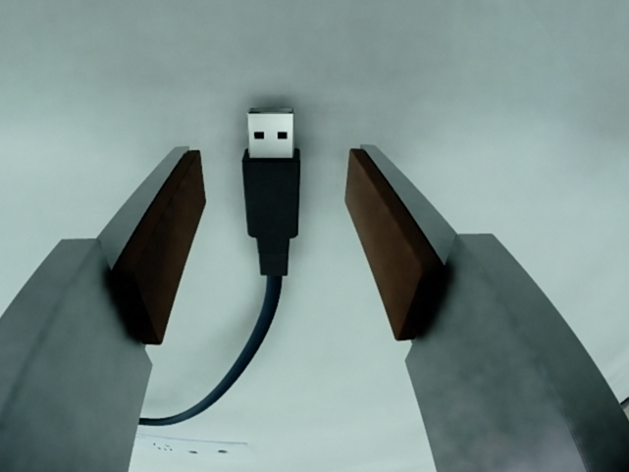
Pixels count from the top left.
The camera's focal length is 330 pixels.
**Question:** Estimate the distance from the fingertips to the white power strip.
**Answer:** The distance separating the white power strip from the fingertips is 29.3 cm.

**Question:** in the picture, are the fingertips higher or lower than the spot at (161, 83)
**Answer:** The fingertips are lower in the picture.

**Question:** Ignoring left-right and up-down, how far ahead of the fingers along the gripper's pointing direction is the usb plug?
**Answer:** In the pointing direction, the distance still to close between the jaws and the usb plug is 0.6 cm.

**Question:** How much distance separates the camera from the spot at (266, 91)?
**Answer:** The spot at (266, 91) sits 8.2 cm from the camera.

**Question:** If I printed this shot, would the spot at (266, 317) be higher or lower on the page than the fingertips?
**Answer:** The spot at (266, 317) is lower in the shot.

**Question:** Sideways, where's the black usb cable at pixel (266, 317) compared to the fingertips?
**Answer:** In the left-right direction, the black usb cable at pixel (266, 317) is displaced from the claw by 0.4 cm to the left.

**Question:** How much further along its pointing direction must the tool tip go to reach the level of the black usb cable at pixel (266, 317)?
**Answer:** The approach-axis offset between the TCP and the black usb cable at pixel (266, 317) is 1.1 cm.

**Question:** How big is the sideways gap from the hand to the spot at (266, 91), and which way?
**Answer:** To line the gripper up with the spot at (266, 91), it needs to move 0.2 cm to the left.

